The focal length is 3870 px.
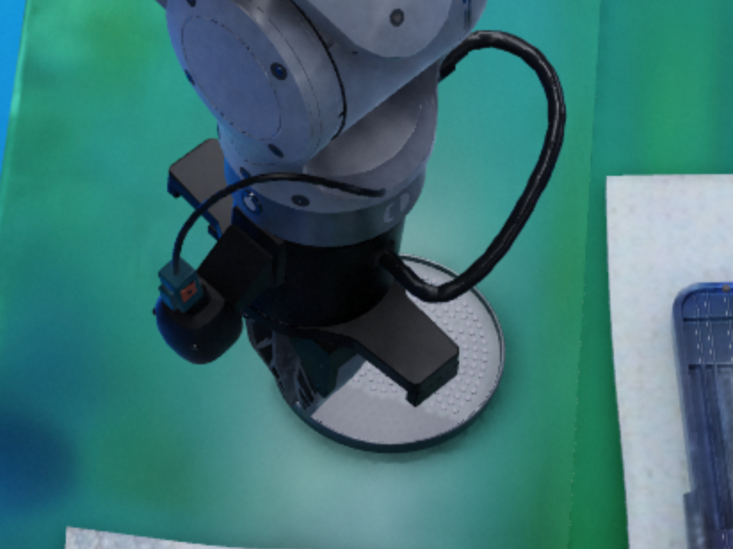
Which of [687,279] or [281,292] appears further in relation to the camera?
[687,279]

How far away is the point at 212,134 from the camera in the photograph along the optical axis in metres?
1.737

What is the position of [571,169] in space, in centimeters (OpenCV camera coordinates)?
(9.2, -4.7, 173.4)

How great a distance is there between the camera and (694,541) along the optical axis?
5.281ft

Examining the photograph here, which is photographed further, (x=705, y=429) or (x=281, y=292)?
(x=705, y=429)

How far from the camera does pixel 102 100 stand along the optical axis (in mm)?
1746

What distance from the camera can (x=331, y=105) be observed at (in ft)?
4.429

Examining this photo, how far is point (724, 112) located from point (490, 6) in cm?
12.1

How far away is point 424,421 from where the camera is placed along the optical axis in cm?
164.6

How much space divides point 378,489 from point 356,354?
0.362 ft

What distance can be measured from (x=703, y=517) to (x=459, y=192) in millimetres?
203

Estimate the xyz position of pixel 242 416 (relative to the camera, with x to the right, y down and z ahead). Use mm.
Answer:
(-53, 61, 1650)

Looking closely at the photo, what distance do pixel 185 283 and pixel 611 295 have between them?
0.310 metres

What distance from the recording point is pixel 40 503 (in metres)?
1.621

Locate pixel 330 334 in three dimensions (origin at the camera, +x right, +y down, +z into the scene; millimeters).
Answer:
(-14, 23, 1494)

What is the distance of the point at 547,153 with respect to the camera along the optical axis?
1465 mm

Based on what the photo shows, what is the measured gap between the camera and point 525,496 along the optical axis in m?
1.633

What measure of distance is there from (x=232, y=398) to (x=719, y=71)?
0.289m

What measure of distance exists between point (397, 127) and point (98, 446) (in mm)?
274

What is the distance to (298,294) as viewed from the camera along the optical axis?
1477mm
